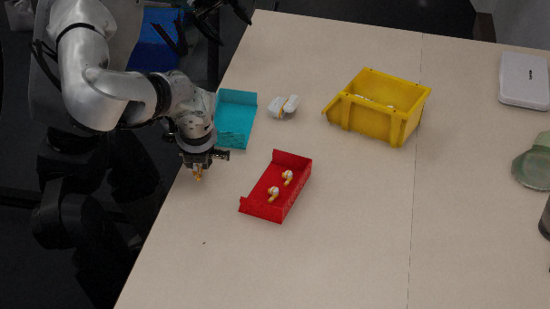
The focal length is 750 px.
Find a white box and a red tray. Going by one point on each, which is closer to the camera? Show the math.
White box: pixel (531, 92), depth ≈ 153.6 cm
Red tray: pixel (260, 194), depth ≈ 124.4 cm
Compare the depths: 124.4 < 153.6
Answer: red tray
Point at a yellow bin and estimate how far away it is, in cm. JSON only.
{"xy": [350, 110], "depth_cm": 138.4}
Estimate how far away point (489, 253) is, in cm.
117.6
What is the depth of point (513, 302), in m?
1.097
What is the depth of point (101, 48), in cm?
97.7
